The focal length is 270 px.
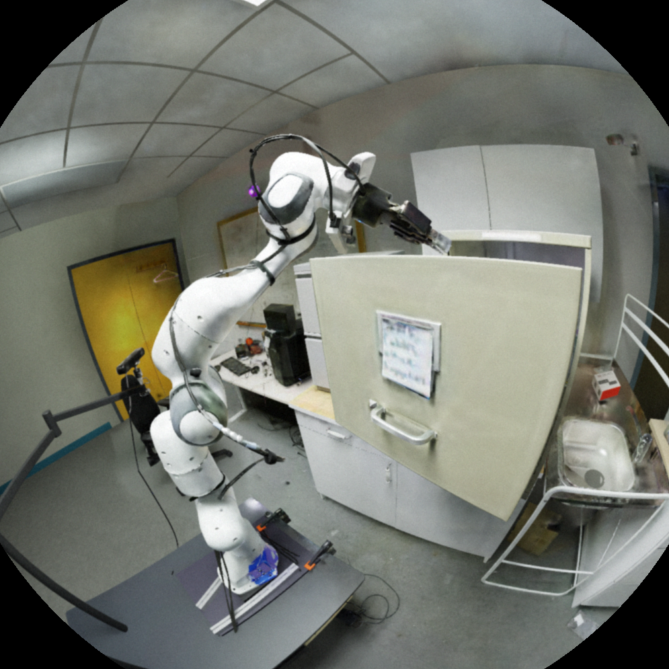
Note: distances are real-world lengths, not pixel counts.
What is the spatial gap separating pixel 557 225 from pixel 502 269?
4.093 ft

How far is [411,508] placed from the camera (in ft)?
3.792

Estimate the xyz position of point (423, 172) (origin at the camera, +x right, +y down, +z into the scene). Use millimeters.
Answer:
(461, -844, 1188)

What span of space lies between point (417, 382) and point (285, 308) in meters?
1.584

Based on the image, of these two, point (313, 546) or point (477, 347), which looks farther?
point (313, 546)

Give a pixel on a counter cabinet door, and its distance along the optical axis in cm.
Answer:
(354, 487), 137.5 cm

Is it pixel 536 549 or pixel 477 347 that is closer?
pixel 477 347

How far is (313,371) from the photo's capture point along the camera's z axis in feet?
4.630

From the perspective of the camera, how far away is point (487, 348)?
219 millimetres

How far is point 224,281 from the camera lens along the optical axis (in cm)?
44.9

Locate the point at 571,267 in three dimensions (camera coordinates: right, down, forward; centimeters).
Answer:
(17.1, -4.9, 14.0)

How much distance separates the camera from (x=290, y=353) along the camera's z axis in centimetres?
187.8

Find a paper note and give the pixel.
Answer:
[405, 369]

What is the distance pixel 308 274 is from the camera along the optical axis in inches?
48.27

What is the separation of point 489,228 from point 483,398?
1221 mm

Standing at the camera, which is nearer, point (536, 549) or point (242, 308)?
point (242, 308)

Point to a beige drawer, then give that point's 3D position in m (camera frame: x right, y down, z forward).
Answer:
(520,280), at (0.146, -0.043, 0.176)

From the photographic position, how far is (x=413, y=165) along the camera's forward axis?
3.930ft

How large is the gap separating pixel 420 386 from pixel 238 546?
0.556 m

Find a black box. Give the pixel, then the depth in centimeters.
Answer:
(277, 321), 176.9 centimeters

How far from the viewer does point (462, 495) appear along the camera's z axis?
0.946ft
